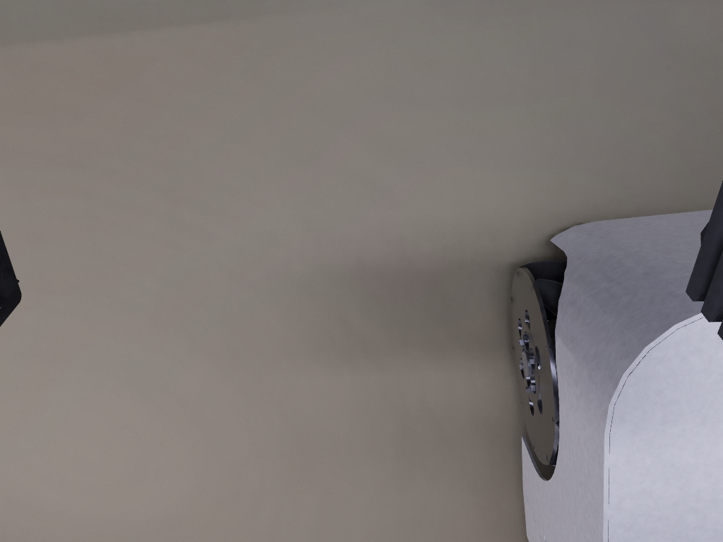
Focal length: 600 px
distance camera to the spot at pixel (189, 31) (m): 0.611
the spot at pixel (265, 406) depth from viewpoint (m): 0.714
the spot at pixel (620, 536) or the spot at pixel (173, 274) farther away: spot at pixel (173, 274)
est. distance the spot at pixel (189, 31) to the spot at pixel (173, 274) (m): 0.260
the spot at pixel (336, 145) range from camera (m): 0.632
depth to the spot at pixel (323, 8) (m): 0.599
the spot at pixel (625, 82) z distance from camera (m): 0.601
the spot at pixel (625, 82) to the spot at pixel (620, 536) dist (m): 0.433
